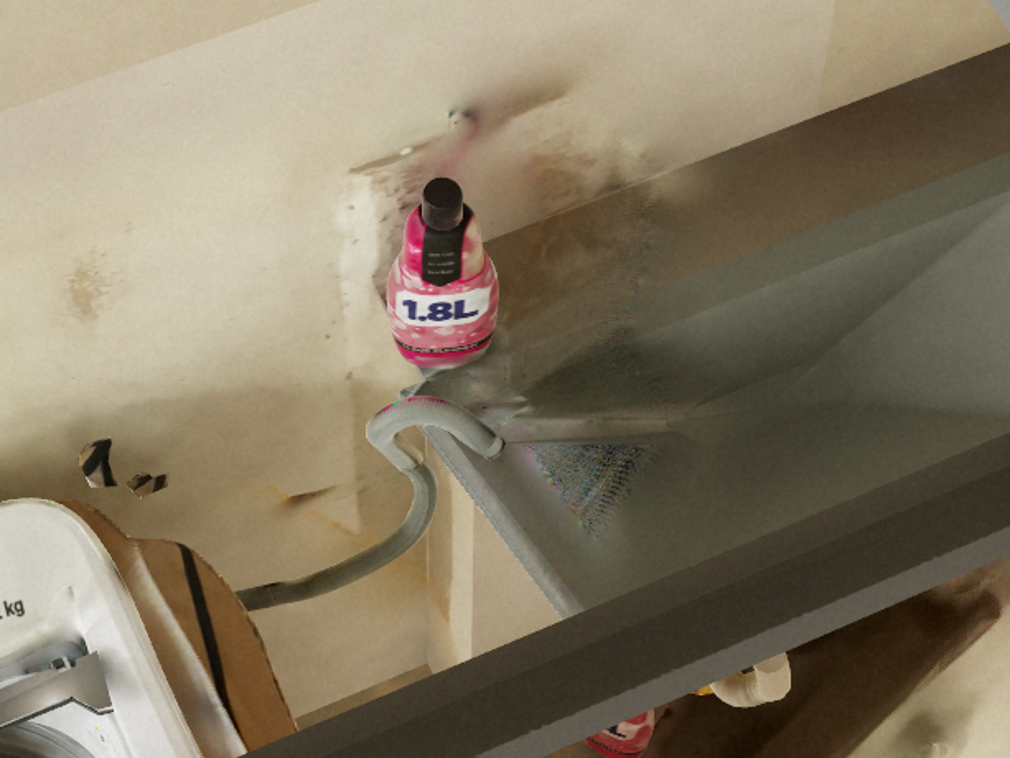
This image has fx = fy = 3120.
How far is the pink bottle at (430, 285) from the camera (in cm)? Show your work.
True size ≈ 11.6 cm
Edges: (387, 285), (497, 285)
Size in pixels = 497 - 387 = 110 px
Distance from the camera = focal length · true size / size in pixels = 3120 · 11.6 / 110 = 329.0 cm
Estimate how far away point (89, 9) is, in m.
2.862
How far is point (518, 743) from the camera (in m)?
1.441
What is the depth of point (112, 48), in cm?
292.2
